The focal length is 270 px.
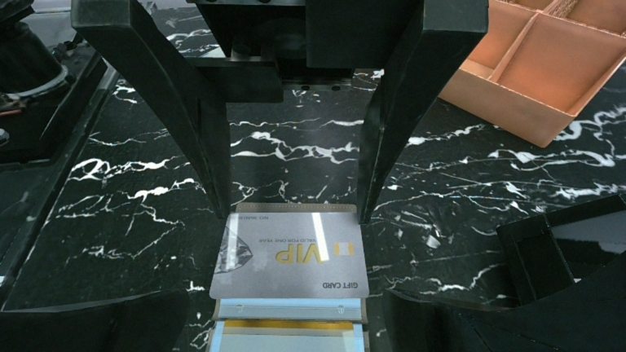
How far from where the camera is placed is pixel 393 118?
4.88 inches

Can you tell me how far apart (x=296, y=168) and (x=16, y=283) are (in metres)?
0.231

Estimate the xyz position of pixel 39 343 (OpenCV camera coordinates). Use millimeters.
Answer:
(-62, 38, 61)

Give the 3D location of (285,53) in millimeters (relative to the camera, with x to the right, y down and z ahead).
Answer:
(-15, -68, 150)

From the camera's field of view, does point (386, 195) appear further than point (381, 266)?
Yes

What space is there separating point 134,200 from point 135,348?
188 mm

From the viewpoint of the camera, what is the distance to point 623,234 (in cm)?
16.7

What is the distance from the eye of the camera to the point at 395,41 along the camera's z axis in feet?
0.374

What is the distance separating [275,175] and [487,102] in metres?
0.242

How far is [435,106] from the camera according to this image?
0.321 m

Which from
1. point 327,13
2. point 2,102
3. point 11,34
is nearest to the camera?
point 327,13

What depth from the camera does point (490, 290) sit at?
0.196 metres

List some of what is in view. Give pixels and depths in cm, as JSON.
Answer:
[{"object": "gold card", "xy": [247, 324], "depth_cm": 17.8}, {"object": "silver card", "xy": [329, 248], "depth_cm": 16.1}]

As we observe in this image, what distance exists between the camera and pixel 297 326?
0.177 meters

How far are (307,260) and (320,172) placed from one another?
0.390ft

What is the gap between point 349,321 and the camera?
0.179 m

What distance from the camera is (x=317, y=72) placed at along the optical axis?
0.172 metres

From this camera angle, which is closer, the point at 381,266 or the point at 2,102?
the point at 381,266
